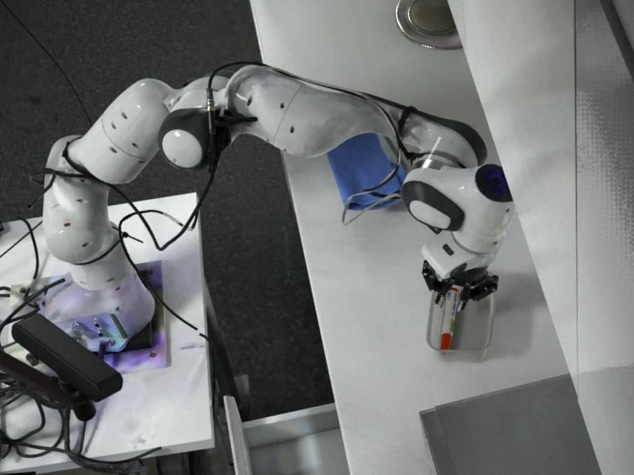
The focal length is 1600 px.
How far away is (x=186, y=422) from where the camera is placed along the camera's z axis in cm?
289.4

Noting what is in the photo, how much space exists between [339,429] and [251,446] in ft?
0.533

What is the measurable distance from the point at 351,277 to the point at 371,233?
10.4cm

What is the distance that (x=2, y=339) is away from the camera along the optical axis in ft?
10.076

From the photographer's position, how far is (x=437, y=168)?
2484 mm

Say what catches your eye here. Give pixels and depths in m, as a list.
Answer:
- marker pen (453, 298): 2.785 m

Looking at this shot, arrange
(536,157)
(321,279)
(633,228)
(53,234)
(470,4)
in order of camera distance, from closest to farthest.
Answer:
(633,228) < (536,157) < (470,4) < (53,234) < (321,279)

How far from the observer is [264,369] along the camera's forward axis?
386.2cm

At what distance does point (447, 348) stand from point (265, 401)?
3.773 ft

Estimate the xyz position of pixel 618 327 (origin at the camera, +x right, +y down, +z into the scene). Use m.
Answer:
(0.290, 0.087, 1.533)

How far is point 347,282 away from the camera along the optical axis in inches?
112.75

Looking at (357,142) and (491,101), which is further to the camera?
(357,142)

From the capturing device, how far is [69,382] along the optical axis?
6.893 feet

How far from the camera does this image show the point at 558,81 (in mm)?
1570

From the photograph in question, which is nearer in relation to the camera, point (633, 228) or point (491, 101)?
point (633, 228)

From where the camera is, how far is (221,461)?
3050mm

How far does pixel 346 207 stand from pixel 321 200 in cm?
30.3

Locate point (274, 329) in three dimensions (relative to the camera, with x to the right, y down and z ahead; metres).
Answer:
(-0.105, 0.226, 3.932)
